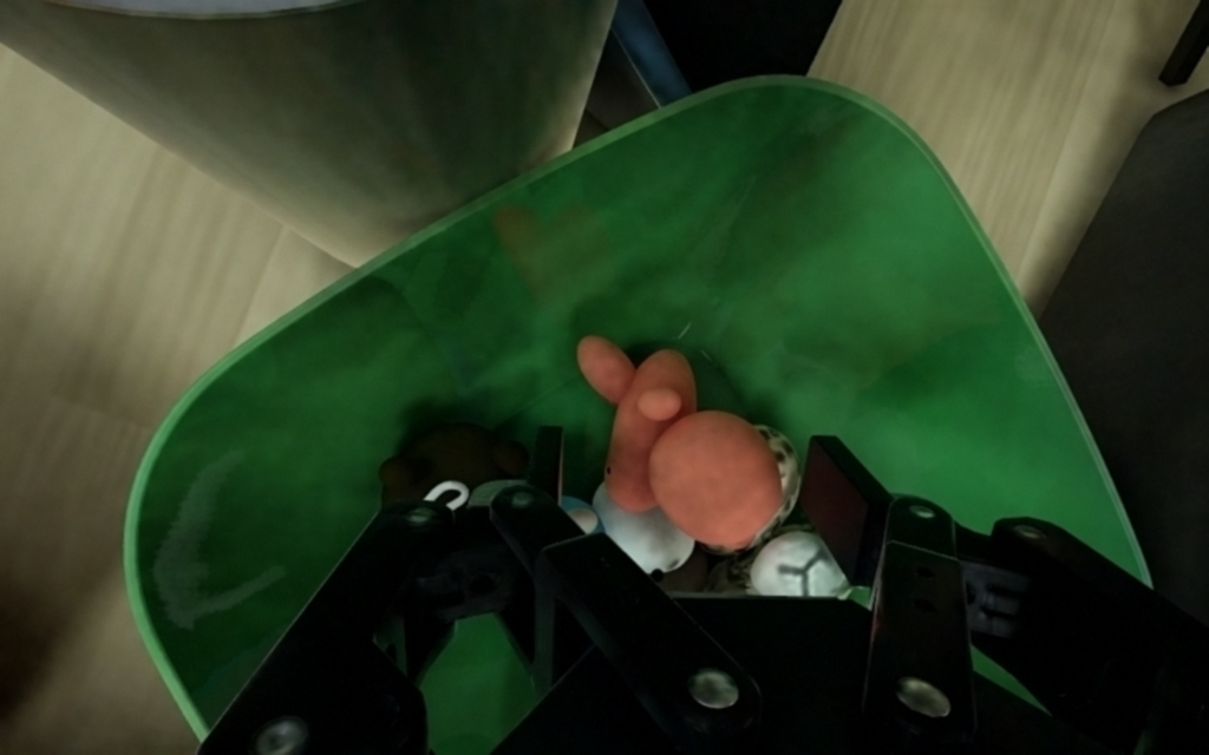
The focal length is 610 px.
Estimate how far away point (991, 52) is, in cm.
23.6
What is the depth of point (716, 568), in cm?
19.8
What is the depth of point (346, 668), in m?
0.078
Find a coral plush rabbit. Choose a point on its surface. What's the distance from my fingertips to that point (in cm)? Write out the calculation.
Where the fingertips would meet: at (681, 453), depth ≈ 17.4 cm
Coral plush rabbit: at (672, 441), depth ≈ 16.4 cm
Forward = object depth - fingertip depth = 16.4 - 17.4 = -1.0 cm
Right of the fingertips ≈ -0.4 cm
Down from the fingertips ≈ -0.4 cm
Total distance = √(forward² + right² + down²) = √((-1.0)² + (-0.4)² + (-0.4)²) = 1.1 cm
